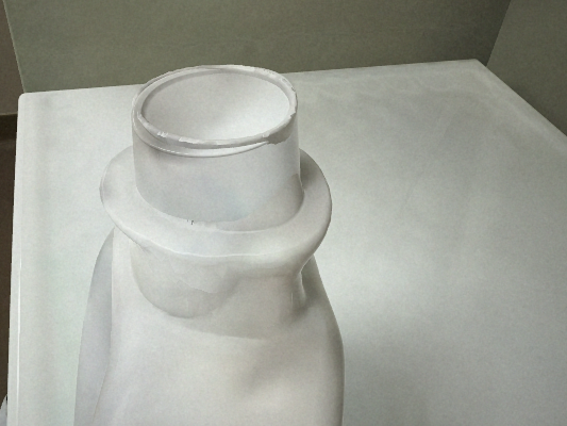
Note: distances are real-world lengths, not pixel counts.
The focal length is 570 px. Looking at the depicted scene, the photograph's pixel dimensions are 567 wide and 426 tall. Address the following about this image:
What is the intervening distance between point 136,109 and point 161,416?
0.08 metres

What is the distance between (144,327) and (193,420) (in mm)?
30

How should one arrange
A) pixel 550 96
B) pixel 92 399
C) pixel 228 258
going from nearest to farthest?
pixel 228 258 → pixel 92 399 → pixel 550 96

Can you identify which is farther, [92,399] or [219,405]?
[92,399]

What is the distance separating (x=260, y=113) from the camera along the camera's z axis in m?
0.15

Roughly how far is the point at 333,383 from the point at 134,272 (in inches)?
2.59

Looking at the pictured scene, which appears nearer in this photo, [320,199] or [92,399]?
[320,199]

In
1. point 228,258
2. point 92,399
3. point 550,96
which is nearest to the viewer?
point 228,258

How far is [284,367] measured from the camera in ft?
0.51

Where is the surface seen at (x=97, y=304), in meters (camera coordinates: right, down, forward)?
(-0.066, 0.032, 0.202)

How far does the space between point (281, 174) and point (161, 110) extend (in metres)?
0.04

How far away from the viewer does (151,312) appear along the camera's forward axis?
0.545ft

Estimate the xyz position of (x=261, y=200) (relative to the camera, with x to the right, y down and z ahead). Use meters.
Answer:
(-0.006, -0.003, 0.147)

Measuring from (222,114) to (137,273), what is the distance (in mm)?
52

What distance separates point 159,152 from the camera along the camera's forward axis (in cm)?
13.9

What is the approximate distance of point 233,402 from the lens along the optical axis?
0.502 ft

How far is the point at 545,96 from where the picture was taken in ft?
3.08

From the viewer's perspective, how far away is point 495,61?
40.77 inches

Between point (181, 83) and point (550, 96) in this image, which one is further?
point (550, 96)

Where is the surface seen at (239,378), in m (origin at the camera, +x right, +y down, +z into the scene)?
(-0.012, 0.045, 0.155)

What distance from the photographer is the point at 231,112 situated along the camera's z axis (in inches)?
6.22

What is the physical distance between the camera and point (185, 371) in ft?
0.51

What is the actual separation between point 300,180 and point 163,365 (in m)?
0.06
